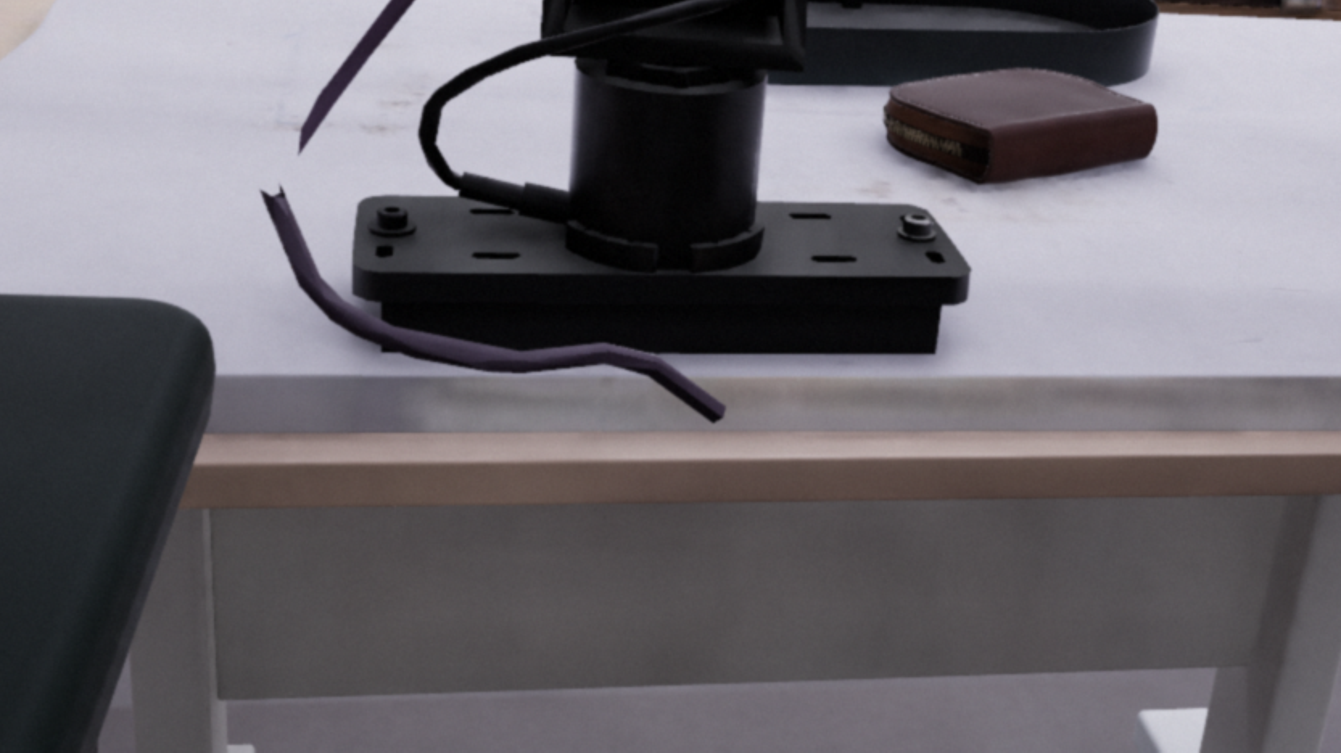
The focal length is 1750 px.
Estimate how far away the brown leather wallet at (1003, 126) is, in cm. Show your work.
Real size: about 12.0 cm
Endpoints: (887, 140), (1155, 108)
Size in pixels = sqrt((1155 - 887)^2 + (140 - 108)^2) = 270 px
Depth = focal length * real size / size in pixels = 1750 * 12.0 / 270 = 77.8 cm
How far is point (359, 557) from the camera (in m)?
1.031
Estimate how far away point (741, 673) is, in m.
1.102
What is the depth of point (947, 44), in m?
0.870
